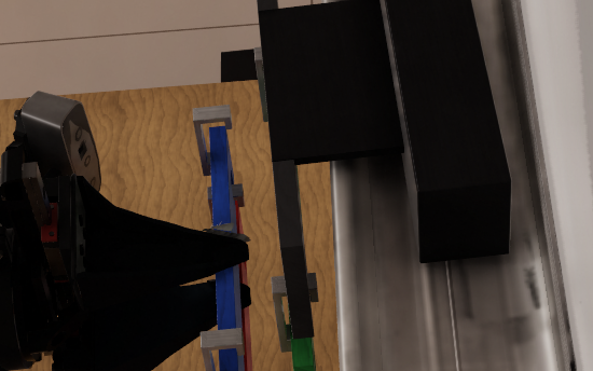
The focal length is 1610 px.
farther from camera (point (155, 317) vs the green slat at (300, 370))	point (155, 317)
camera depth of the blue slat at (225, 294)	69.9 centimeters
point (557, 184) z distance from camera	49.4 centimeters
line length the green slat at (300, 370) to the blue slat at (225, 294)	9.0 centimeters
